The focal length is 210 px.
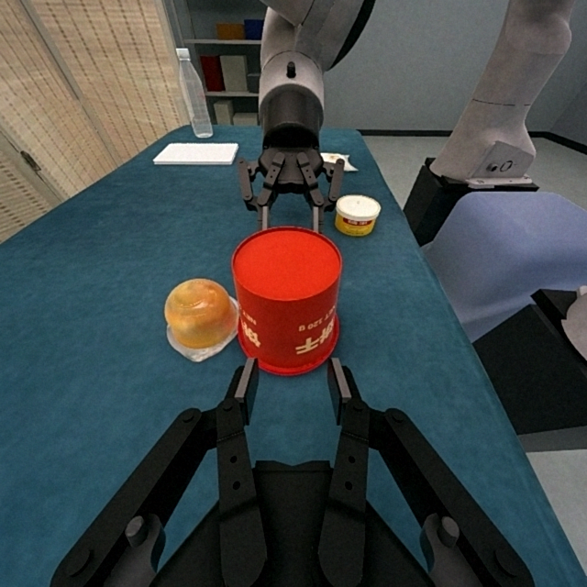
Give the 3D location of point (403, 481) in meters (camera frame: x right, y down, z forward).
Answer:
(0.050, 0.086, 0.096)

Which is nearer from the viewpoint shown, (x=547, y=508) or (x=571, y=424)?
(x=547, y=508)

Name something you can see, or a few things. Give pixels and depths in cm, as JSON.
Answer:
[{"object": "clear water bottle", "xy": [201, 114], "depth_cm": 69.4}, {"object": "small orange snack cup", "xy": [188, 304], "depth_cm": 21.3}, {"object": "small yellow round container", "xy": [348, 229], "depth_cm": 37.5}, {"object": "large red round tub", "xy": [283, 287], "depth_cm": 15.8}, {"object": "white spiral notebook", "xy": [225, 153], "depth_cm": 62.2}]

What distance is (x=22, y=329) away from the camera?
254 millimetres

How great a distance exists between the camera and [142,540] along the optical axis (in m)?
0.07

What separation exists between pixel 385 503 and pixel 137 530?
176 mm

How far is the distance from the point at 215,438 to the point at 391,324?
228mm

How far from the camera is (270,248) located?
0.19 meters

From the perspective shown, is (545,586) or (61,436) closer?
(545,586)

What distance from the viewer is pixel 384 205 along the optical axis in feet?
1.48

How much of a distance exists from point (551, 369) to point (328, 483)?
1.154 ft

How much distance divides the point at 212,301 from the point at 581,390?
41.1 cm

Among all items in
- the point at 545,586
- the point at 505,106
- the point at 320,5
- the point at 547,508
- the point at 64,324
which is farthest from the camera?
the point at 505,106

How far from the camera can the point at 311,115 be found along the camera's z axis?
0.25 m

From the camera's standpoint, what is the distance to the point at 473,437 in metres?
0.19

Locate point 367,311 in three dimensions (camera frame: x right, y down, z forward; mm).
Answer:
(97, 23, 276)

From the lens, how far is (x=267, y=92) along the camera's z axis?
25.2 cm

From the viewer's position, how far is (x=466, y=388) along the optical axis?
216mm
